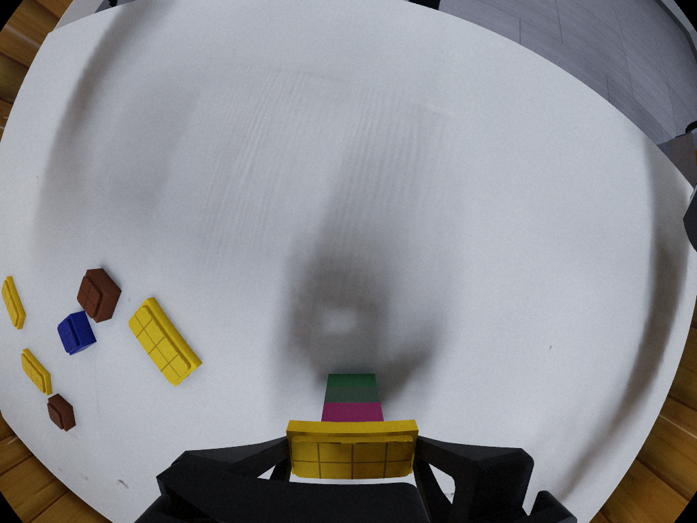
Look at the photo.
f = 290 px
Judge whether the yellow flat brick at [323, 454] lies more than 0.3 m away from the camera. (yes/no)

no

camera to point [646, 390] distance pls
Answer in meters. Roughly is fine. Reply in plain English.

The z-distance from the camera to point [646, 390] is 0.19 m.

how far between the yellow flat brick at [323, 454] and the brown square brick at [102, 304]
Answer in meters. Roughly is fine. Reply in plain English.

The 3D distance between the yellow flat brick at [323, 454] and the brown square brick at [102, 304] comes to 0.20 m.

